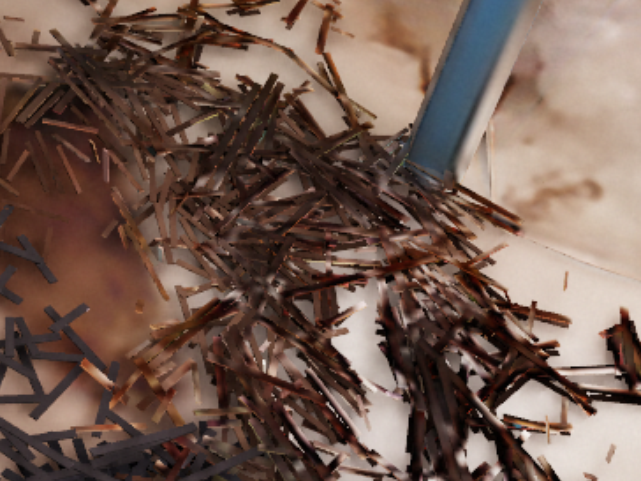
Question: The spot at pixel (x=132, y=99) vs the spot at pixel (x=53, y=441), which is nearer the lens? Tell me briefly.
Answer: Closer: the spot at pixel (x=53, y=441)

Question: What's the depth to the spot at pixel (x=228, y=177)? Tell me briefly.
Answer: About 935 millimetres from the camera.

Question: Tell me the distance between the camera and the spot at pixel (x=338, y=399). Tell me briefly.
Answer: 857 millimetres or so.

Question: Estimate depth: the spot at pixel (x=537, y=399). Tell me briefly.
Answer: Approximately 893 millimetres.

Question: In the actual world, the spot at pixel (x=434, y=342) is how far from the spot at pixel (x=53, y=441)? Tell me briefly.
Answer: Around 215 millimetres, point to point.

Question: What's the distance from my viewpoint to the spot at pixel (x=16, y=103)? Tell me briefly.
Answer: Around 947 millimetres.

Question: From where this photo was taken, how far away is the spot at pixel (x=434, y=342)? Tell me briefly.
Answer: The camera is 888 millimetres from the spot at pixel (x=434, y=342).

